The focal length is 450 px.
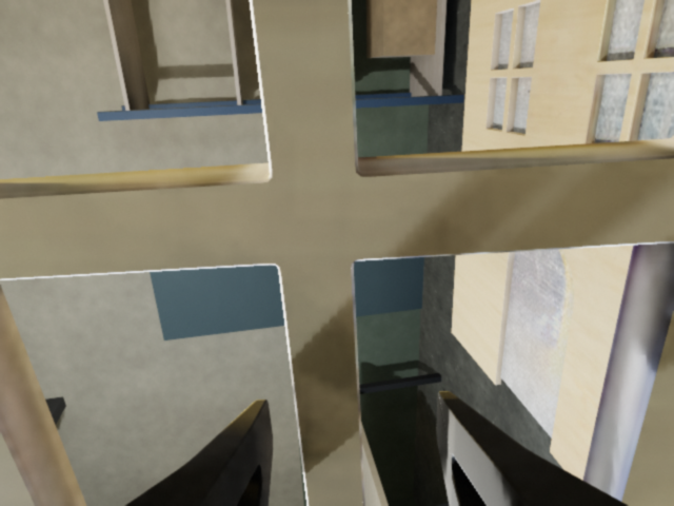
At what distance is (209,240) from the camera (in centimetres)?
7.7

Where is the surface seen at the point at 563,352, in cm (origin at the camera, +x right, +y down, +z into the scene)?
(37.4, 16.4, 73.6)

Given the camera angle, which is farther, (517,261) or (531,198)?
(517,261)

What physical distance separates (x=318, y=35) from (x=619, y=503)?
7.5 cm

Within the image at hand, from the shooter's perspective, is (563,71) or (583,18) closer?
(583,18)

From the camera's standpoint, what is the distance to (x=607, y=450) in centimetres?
10.7

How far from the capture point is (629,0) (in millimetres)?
548

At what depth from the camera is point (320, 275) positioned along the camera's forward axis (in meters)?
0.08

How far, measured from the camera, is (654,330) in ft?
0.29

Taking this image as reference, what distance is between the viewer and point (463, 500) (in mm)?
92

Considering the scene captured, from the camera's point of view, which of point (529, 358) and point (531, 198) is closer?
point (531, 198)

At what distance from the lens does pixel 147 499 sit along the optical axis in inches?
2.52

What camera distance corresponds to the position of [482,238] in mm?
77

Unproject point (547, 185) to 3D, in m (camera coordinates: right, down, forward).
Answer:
(0.035, -0.011, 0.074)

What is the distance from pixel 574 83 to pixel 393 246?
0.69 meters

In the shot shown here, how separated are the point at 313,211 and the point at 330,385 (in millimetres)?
36

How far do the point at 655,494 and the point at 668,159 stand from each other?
0.08 metres
